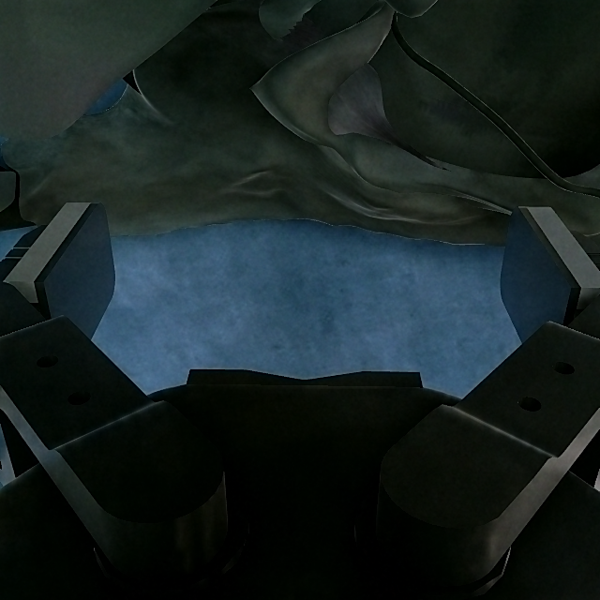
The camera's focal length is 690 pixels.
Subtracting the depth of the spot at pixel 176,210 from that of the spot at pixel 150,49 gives -10.5 centimetres.
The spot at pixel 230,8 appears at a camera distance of 19.9 centimetres.
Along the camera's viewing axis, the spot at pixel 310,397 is 8.7 centimetres out.
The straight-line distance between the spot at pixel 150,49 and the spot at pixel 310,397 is 7.4 centimetres.
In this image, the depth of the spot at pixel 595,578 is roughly 6.4 centimetres.
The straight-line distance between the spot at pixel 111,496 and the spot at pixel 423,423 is 3.1 centimetres.
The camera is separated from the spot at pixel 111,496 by 6.1 centimetres.
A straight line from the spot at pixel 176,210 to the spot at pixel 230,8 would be 6.5 centimetres long.
